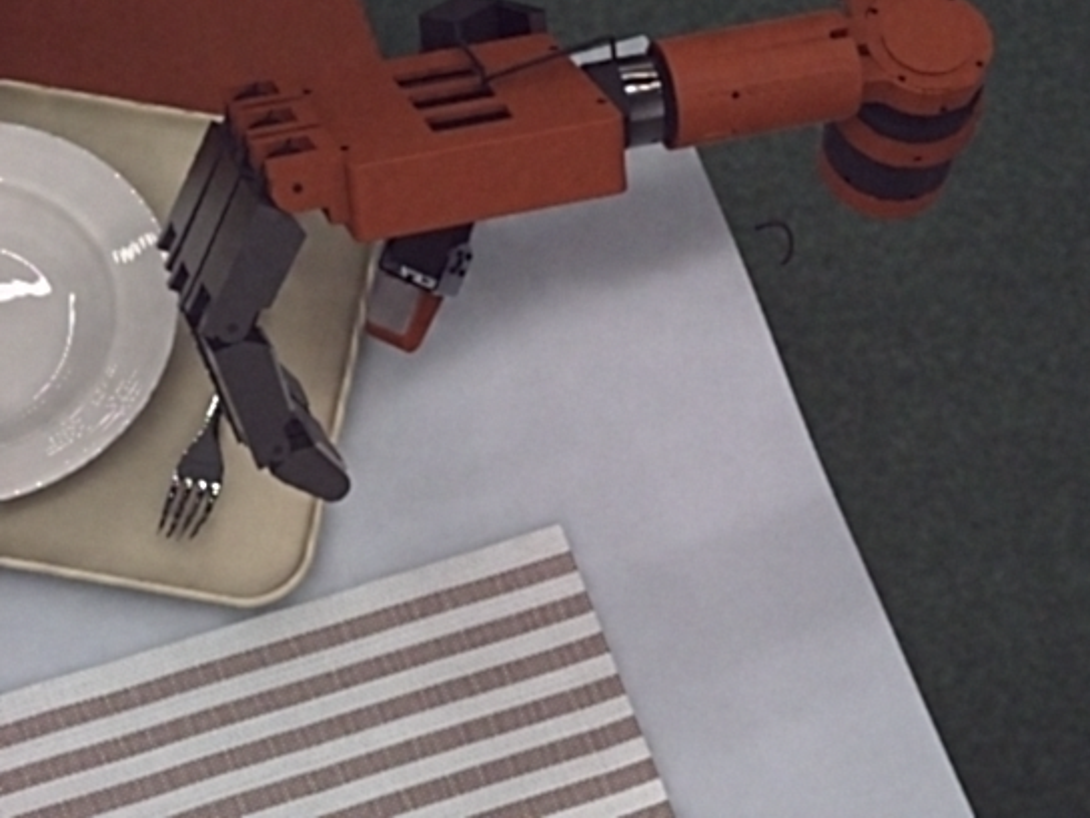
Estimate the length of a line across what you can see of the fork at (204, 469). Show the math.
Real span: about 2.4 cm
Opposite edges: (178, 461), (224, 476)
Span in the image = sqrt((224 - 178)^2 + (476 - 461)^2) = 48 px
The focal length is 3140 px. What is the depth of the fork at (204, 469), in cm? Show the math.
Depth = focal length * real span / span in the image = 3140 * 2.4 / 48 = 157.0 cm
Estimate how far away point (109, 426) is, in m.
1.519
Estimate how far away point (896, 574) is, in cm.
226.5
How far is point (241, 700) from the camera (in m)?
1.505
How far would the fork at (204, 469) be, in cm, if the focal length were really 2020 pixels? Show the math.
Depth = focal length * real span / span in the image = 2020 * 2.4 / 48 = 101.0 cm
